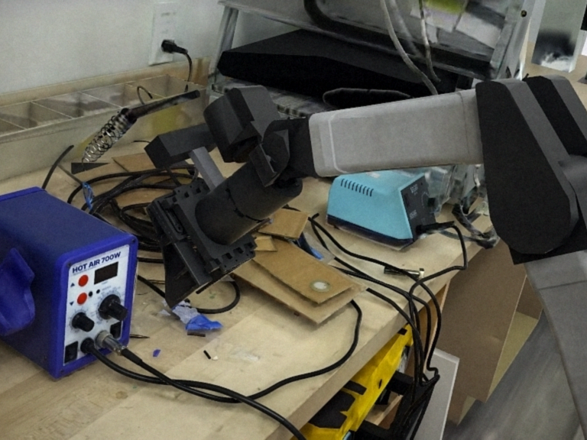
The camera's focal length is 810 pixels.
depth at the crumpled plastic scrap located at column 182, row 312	949mm
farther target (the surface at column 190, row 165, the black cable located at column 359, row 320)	the surface at column 190, row 165
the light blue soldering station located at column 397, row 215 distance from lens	1208mm
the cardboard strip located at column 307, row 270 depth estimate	1033mm
